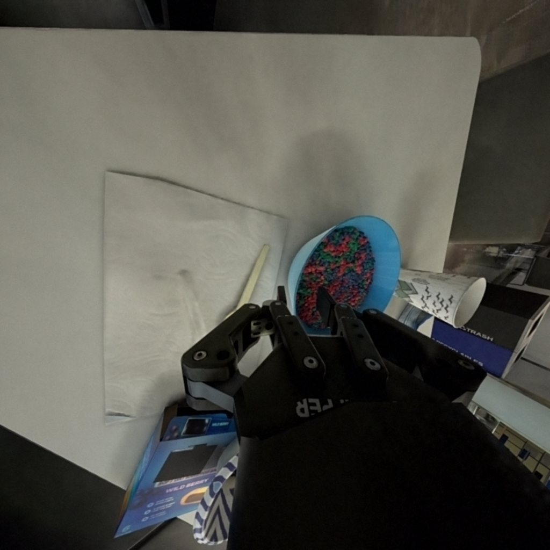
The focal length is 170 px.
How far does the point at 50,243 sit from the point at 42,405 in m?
0.167

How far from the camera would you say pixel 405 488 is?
24mm

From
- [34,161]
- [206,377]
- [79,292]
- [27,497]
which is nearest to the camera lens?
[206,377]

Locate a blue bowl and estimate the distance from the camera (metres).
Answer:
[378, 292], 0.261 metres

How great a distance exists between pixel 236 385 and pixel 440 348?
4.03 inches

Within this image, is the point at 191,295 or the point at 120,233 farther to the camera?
the point at 191,295

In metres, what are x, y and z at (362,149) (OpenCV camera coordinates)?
(0.123, -0.176, 0.234)

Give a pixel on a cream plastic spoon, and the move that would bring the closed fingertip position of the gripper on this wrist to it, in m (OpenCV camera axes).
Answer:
(246, 291), offset (-0.061, 0.001, 0.043)

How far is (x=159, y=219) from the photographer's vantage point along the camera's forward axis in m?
0.161

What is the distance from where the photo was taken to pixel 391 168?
0.874ft

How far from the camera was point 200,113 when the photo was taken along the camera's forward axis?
15.2cm

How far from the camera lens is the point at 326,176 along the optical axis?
0.733 feet

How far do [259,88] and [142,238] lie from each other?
0.186 m

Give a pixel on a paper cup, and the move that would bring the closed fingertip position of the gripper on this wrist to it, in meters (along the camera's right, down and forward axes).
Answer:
(457, 292), offset (0.249, 0.007, 0.081)

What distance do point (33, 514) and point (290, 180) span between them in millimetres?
998

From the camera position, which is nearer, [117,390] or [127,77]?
[127,77]

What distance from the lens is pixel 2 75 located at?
107 millimetres

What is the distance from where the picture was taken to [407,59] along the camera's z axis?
22.2 cm

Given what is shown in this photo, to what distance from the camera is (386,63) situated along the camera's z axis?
211 millimetres

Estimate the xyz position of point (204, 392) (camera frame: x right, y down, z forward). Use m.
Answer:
(-0.030, 0.050, 0.072)
